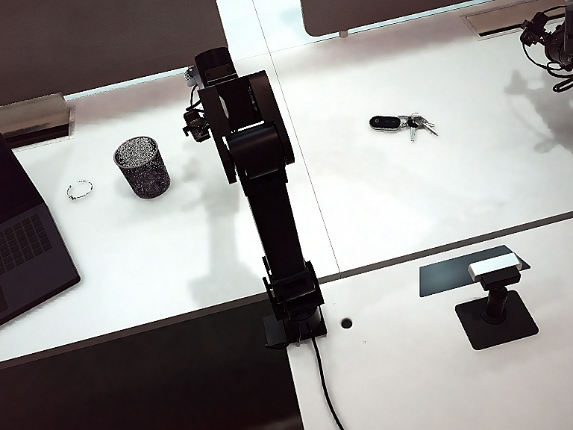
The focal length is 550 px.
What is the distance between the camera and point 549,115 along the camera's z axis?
115.0 cm

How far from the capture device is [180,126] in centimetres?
129.5

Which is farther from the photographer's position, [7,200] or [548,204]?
[7,200]

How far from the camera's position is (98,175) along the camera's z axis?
123.2cm

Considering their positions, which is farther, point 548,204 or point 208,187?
point 208,187

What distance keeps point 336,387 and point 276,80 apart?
0.786 meters

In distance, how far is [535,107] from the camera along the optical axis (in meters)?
1.170

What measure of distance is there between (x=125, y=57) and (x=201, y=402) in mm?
998

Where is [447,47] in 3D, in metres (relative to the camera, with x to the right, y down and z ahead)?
(0.397, -0.414, 1.342)

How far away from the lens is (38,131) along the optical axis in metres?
1.422

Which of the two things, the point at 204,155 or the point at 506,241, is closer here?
the point at 506,241

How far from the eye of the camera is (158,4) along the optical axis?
1.268 metres

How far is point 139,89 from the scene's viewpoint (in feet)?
4.612

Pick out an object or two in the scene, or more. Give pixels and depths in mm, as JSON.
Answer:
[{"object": "mesh pen pot", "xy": [157, 184], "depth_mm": 1185}]

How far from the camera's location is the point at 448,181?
3.534 feet

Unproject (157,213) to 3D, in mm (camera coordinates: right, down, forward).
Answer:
(-262, -2, 1135)

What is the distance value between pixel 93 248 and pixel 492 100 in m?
0.902

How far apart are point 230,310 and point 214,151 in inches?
30.22
